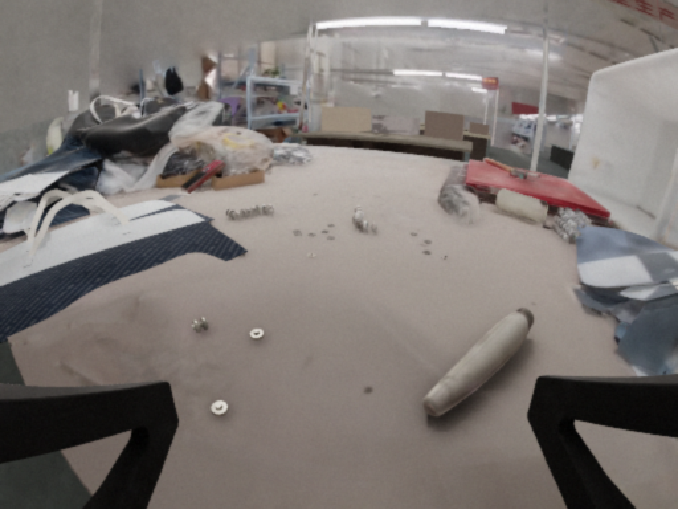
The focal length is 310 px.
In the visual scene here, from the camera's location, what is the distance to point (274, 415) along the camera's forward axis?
0.621ft

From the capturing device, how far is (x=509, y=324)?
231mm

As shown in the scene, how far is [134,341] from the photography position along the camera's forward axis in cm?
24.0

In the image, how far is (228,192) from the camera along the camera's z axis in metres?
0.70

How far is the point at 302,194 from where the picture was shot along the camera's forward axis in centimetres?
68.5

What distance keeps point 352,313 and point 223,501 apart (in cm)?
20.7

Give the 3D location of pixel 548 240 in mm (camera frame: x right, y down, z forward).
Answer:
(395, -26, 484)

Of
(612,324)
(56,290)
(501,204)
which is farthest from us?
(501,204)

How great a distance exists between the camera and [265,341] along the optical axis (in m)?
0.26

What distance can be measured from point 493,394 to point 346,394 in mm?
115

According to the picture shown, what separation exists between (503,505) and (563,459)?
0.13m

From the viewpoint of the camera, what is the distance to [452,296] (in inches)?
12.83

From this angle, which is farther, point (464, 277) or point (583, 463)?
point (464, 277)

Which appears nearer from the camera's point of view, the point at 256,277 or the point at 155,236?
the point at 256,277

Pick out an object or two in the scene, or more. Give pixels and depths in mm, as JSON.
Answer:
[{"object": "small cardboard tray", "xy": [257, 176], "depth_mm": 775}, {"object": "black bag", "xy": [137, 137], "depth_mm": 710}]

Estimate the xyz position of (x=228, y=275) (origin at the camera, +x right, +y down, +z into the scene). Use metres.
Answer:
(-0.135, 0.025, 0.358)

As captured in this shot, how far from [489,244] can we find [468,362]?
311 millimetres

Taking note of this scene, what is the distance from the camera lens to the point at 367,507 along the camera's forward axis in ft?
0.43
